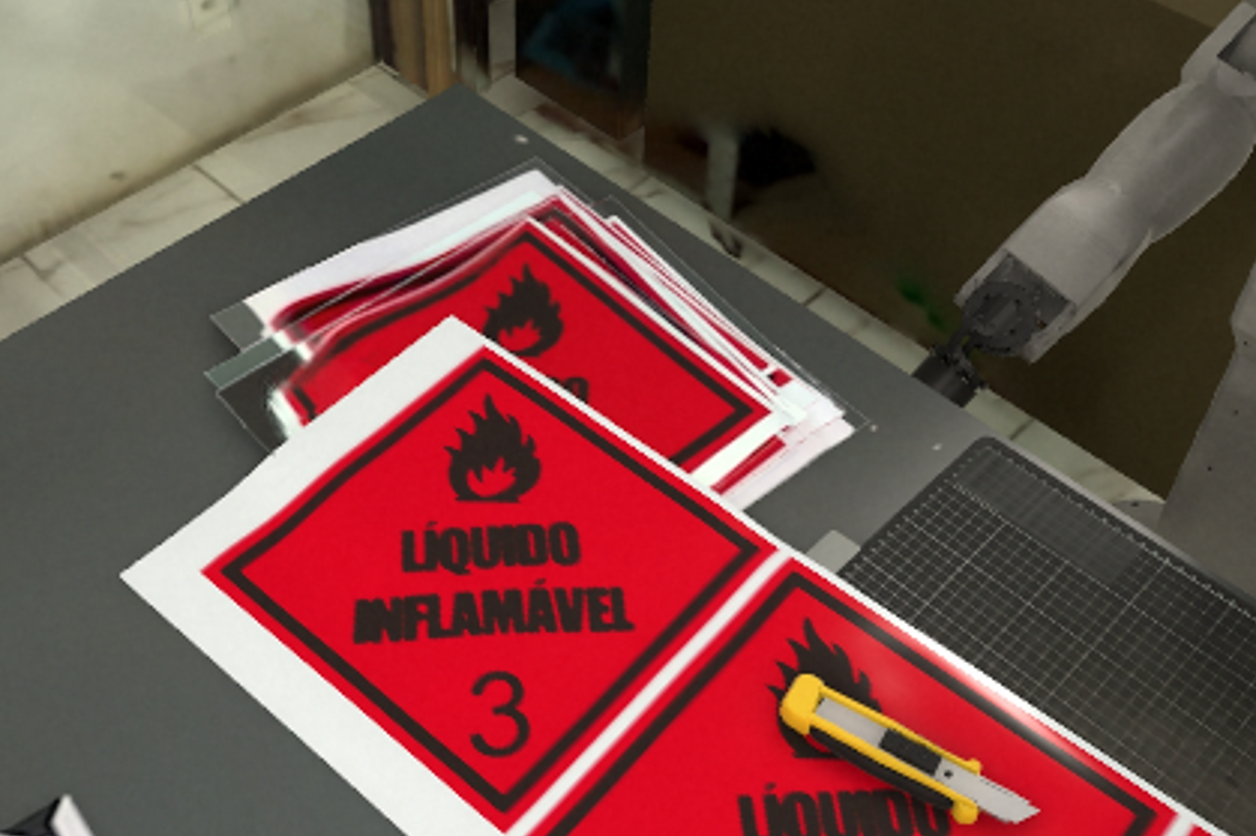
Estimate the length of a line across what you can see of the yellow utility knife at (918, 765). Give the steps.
Real span ≈ 16.0 cm
Endpoints: (785, 694), (1021, 820)
Apparent span = √((1021 − 785)² + (820 − 694)²) = 268 px
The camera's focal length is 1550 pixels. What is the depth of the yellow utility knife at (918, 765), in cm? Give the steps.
Distance from the camera = focal length × real span ÷ apparent span = 1550 × 16.0 ÷ 268 = 92.5 cm
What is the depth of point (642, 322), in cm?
127.3
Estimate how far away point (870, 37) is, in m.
2.459
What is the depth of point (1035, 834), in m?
0.959
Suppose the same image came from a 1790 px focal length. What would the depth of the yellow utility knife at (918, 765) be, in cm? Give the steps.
Distance from the camera = focal length × real span ÷ apparent span = 1790 × 16.0 ÷ 268 = 106.9 cm
